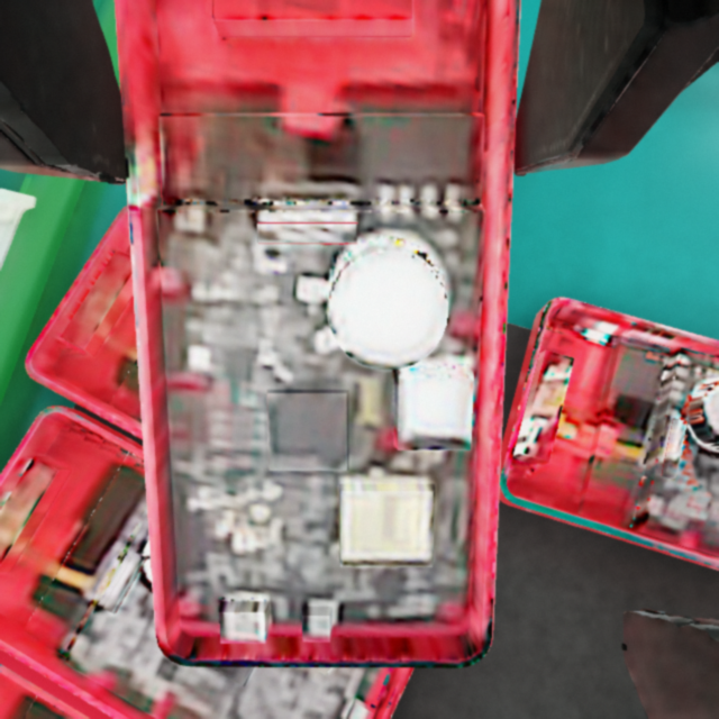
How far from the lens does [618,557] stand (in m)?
0.182

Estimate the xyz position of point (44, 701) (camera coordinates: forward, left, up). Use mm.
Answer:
(171, 87, -95)

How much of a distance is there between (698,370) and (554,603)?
0.081 m

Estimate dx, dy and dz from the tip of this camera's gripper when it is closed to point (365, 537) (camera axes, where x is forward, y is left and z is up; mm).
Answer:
(38, -9, 0)

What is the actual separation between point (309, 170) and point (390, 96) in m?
0.019

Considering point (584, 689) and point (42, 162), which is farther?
point (584, 689)

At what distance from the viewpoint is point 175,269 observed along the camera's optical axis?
4.24 inches

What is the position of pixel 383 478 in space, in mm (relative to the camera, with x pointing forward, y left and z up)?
(115, -4, -22)

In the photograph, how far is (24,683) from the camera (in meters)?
0.164

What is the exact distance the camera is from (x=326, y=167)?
10.8 cm

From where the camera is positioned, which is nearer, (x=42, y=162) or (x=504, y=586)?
(x=42, y=162)

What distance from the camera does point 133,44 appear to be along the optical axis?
98 mm

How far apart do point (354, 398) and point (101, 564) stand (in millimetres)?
112

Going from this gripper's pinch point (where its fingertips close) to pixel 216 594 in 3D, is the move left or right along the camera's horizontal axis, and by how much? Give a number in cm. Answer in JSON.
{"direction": "left", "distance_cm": 2.0}

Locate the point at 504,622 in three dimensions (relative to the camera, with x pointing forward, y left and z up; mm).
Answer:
(178, -42, -76)

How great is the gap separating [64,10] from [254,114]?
35 mm

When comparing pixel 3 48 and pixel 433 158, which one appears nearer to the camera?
pixel 3 48

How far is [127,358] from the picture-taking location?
193mm

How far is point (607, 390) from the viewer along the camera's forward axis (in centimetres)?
18.7

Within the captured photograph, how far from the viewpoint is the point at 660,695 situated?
0.213 ft

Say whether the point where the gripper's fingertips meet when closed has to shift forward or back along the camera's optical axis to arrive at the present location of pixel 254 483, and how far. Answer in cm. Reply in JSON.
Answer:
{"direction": "forward", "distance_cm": 3.9}

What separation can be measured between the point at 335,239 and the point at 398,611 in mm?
72

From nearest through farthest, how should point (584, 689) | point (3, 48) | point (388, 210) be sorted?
point (3, 48) < point (388, 210) < point (584, 689)

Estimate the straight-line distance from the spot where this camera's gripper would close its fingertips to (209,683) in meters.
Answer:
0.112

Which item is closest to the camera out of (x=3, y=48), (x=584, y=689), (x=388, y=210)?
(x=3, y=48)

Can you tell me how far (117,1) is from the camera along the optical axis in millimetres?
96

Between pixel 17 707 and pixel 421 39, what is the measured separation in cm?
19.7
